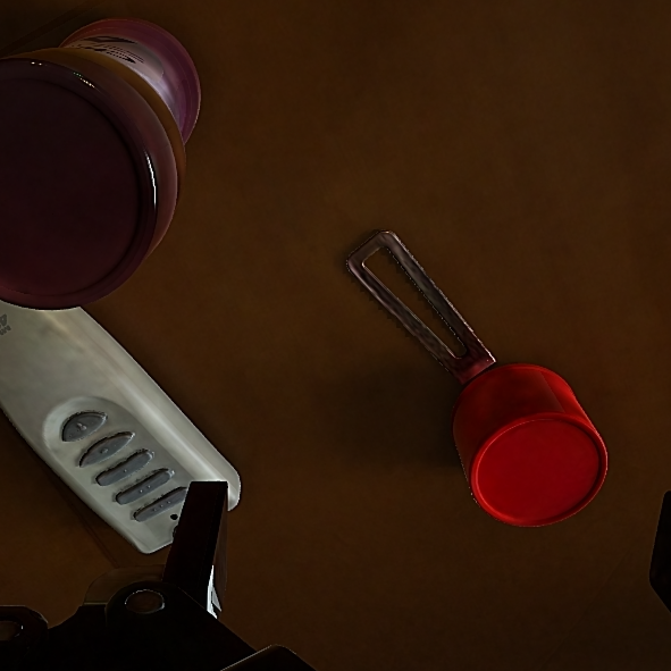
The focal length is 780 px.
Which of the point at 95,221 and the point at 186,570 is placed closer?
the point at 186,570

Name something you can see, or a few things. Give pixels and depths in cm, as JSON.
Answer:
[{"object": "red round container", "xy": [519, 446], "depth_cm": 27.5}]

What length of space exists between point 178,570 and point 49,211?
0.246 ft

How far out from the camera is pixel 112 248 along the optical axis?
0.507 ft

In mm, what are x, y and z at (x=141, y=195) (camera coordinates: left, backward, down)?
(37, -150, -27)

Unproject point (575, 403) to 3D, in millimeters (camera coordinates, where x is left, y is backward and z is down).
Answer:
(-87, -286, 25)

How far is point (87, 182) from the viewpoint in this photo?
14.9 cm

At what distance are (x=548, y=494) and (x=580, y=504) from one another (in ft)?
0.042

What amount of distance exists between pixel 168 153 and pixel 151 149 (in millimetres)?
12

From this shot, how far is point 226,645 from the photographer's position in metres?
0.098

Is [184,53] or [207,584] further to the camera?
[184,53]

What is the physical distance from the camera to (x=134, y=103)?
0.496 ft

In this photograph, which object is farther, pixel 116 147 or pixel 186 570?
pixel 116 147

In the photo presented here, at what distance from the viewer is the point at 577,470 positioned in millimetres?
281

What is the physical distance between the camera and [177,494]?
29.4 cm

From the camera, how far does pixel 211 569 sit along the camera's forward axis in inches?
4.75

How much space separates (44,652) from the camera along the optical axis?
0.324 feet
